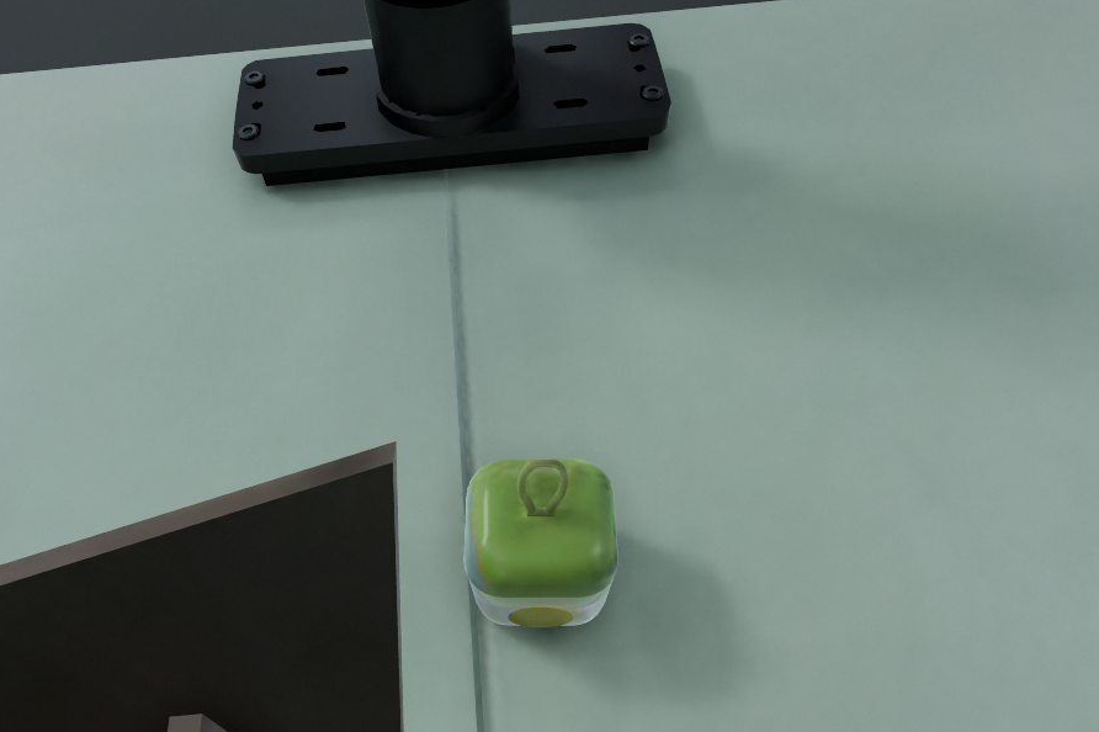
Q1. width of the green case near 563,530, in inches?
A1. 1.8

